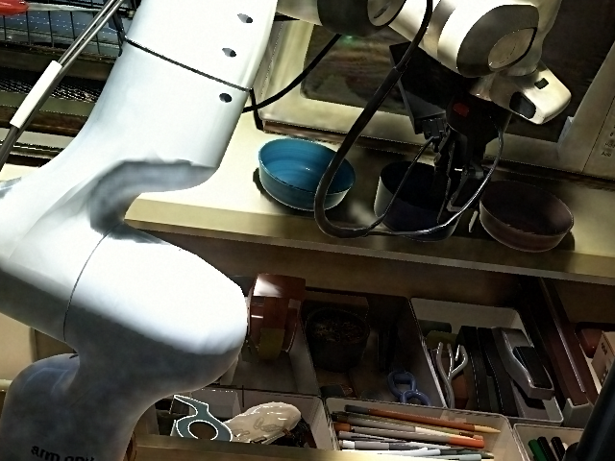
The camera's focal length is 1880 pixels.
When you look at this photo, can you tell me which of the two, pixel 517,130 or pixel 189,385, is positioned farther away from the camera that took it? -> pixel 517,130
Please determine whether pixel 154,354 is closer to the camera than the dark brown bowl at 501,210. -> Yep.
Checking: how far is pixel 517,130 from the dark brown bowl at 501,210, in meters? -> Somewhere around 0.12 meters.
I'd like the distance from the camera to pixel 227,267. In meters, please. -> Roughly 2.38 meters.
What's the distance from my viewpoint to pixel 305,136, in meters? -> 2.33 meters.
